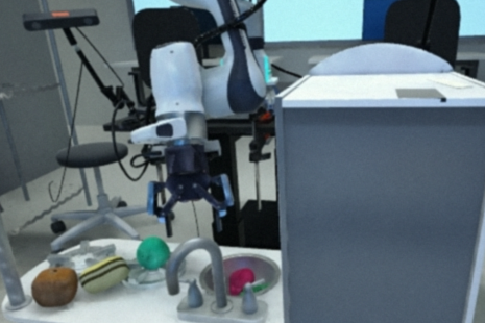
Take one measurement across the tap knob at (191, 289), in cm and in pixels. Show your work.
Physical size: about 5.4 cm
Endpoints: (188, 279), (197, 308)
Size in the image = sqrt((197 - 188)^2 + (308 - 279)^2) = 30 px
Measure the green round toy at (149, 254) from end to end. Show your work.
Physical size: about 6.2 cm
Endpoints: (140, 264), (163, 241)
Size in the image = sqrt((163 - 140)^2 + (264 - 241)^2) = 33 px
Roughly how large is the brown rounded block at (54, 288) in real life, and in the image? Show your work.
Physical size: about 7.4 cm
Endpoints: (54, 267), (54, 307)
Size in the image = 307 - 267 = 40 px
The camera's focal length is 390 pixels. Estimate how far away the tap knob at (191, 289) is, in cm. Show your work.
Distance from the camera = focal length * physical size / size in the image = 390 * 5.4 / 30 = 70.2 cm
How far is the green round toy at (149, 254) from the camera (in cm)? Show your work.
Distance from the camera = focal length * physical size / size in the image = 390 * 6.2 / 33 = 73.3 cm
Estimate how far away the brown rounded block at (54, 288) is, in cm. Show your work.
Distance from the camera = focal length * physical size / size in the image = 390 * 7.4 / 40 = 72.2 cm
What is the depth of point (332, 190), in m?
0.50
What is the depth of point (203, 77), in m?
0.74
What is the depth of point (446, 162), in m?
0.46
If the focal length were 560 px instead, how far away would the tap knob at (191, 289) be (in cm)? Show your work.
Distance from the camera = focal length * physical size / size in the image = 560 * 5.4 / 30 = 100.8 cm
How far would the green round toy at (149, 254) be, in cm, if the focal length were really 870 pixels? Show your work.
Distance from the camera = focal length * physical size / size in the image = 870 * 6.2 / 33 = 163.5 cm
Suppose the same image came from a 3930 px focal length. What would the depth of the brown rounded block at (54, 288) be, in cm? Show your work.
Distance from the camera = focal length * physical size / size in the image = 3930 * 7.4 / 40 = 727.0 cm
